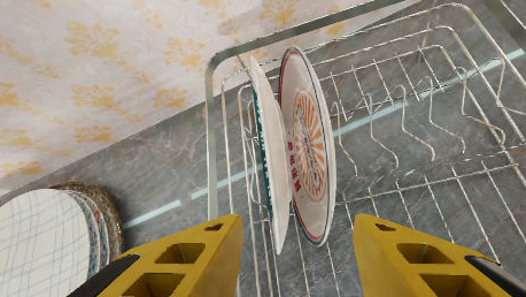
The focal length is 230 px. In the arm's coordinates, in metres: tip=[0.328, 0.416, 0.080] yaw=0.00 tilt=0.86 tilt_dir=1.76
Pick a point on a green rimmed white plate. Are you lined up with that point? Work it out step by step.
Green rimmed white plate: pixel (279, 207)
Where the gripper would land if it went straight down: (322, 225)
Gap right in the picture ≈ -0.022 m
Gap up in the picture ≈ 0.010 m
Picture right, in the arm's axes = (cos(yaw), sin(yaw)) = (cos(0.00), sin(0.00)) = (1.000, 0.000)
Picture up, in the arm's axes = (-sin(yaw), cos(yaw)) = (0.000, 1.000)
Move = gap right * picture right + gap up * picture up = -0.022 * (1.000, 0.000) + 0.010 * (0.000, 1.000) = (-0.022, 0.010) m
New position = tip + move = (0.328, 0.416) + (-0.022, 0.010) = (0.306, 0.426) m
Length of the move = sqrt((-0.022)^2 + 0.010^2) = 0.024 m
Lined up (within 0.02 m)? 0.024 >= 0.02, so no
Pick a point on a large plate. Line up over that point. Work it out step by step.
Large plate: pixel (102, 222)
Where the gripper would land if it went straight down: (322, 225)
Gap right in the picture ≈ -0.315 m
Gap up in the picture ≈ 0.003 m
Picture right, in the arm's axes = (cos(yaw), sin(yaw)) = (cos(0.00), sin(0.00)) = (1.000, 0.000)
Picture up, in the arm's axes = (-sin(yaw), cos(yaw)) = (0.000, 1.000)
Move = gap right * picture right + gap up * picture up = -0.315 * (1.000, 0.000) + 0.003 * (0.000, 1.000) = (-0.315, 0.003) m
New position = tip + move = (0.328, 0.416) + (-0.315, 0.003) = (0.013, 0.419) m
Length of the move = sqrt((-0.315)^2 + 0.003^2) = 0.315 m
Lined up to begin with (within 0.02 m)? 0.315 >= 0.02, so no
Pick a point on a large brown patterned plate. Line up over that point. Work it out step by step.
Large brown patterned plate: pixel (114, 225)
Where the gripper would land if it went straight down: (322, 225)
Gap right in the picture ≈ -0.302 m
Gap up in the picture ≈ 0.000 m
Picture right, in the arm's axes = (cos(yaw), sin(yaw)) = (cos(0.00), sin(0.00)) = (1.000, 0.000)
Picture up, in the arm's axes = (-sin(yaw), cos(yaw)) = (0.000, 1.000)
Move = gap right * picture right + gap up * picture up = -0.302 * (1.000, 0.000) + 0.000 * (0.000, 1.000) = (-0.302, 0.000) m
New position = tip + move = (0.328, 0.416) + (-0.302, 0.000) = (0.026, 0.416) m
Length of the move = sqrt((-0.302)^2 + 0.000^2) = 0.302 m
Lined up to begin with (within 0.02 m)? 0.302 >= 0.02, so no
